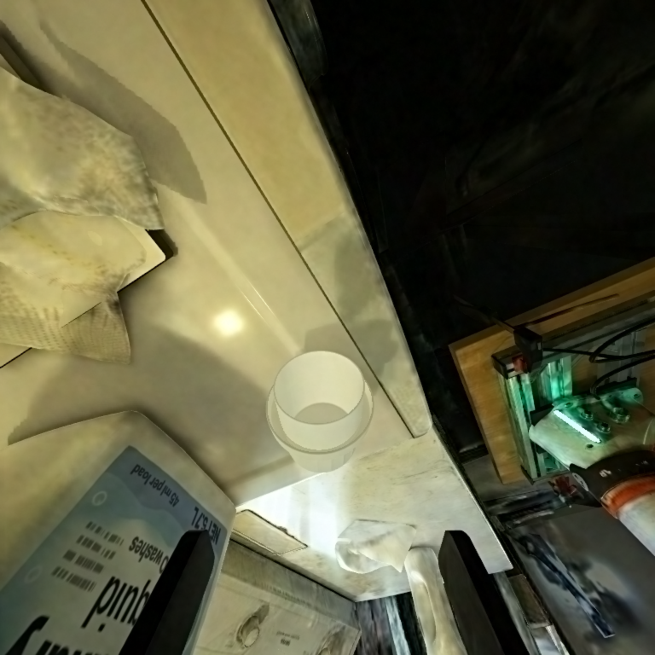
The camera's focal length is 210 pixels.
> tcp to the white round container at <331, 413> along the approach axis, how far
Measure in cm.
8.9 cm forward.
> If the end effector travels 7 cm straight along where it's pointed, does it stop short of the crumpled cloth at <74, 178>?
No.
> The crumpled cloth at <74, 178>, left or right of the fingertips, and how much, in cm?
10.7 cm left.
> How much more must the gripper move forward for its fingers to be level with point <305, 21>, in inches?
Estimated 4.8 in.
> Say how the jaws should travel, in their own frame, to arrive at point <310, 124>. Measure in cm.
Move the gripper 0.9 cm left, 16.8 cm up and 7.5 cm forward.
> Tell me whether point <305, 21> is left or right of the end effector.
Easy: left.
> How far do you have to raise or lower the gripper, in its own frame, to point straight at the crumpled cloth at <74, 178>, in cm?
Move 13.3 cm up.
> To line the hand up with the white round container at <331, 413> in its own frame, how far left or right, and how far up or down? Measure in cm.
You'd move 0.4 cm right and 2.8 cm down.
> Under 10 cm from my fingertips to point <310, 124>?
No.
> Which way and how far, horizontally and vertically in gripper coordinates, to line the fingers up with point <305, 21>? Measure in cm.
The in-plane displacement from the gripper axis to point <305, 21> amounts to 1.3 cm left and 24.3 cm up.
